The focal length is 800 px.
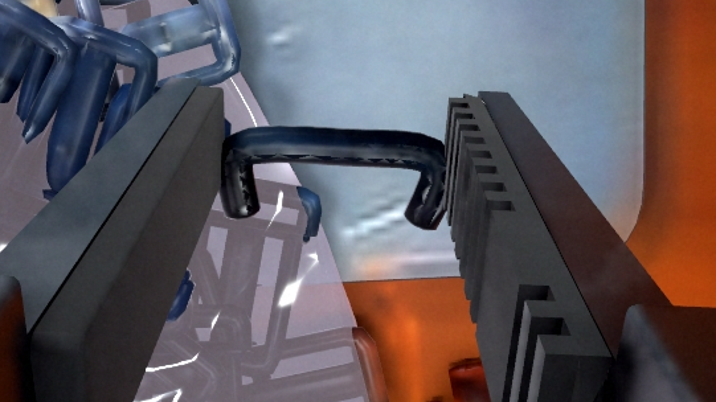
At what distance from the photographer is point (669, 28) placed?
6.54 inches

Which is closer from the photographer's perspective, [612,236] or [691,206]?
[612,236]

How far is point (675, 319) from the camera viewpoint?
4.3 cm

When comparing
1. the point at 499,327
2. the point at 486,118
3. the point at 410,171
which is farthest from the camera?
the point at 410,171

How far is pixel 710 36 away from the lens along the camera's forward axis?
16.6 cm

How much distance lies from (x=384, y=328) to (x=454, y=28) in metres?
0.07

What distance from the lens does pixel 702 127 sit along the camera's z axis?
17.0 centimetres

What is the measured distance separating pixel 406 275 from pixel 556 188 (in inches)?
4.15

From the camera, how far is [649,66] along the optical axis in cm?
16.8

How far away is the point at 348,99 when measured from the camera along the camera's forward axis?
16.5 cm

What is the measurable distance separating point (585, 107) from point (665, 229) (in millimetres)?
34

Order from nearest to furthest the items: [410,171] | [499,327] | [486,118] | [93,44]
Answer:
[499,327], [486,118], [93,44], [410,171]

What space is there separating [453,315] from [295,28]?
0.07m

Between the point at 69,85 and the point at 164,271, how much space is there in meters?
0.09

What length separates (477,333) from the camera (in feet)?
0.23

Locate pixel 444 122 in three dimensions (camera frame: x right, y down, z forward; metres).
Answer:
(0.018, -0.016, 0.166)

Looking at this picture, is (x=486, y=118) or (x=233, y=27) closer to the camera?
(x=486, y=118)

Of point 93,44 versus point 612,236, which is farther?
point 93,44

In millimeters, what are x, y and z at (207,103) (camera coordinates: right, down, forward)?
(-17, -11, 88)

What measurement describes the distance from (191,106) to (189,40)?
7.4 centimetres

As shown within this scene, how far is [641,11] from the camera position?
16.0 centimetres

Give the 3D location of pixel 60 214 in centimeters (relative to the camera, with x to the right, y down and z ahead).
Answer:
(-2.2, 0.1, 5.9)

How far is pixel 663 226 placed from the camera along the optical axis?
0.17m
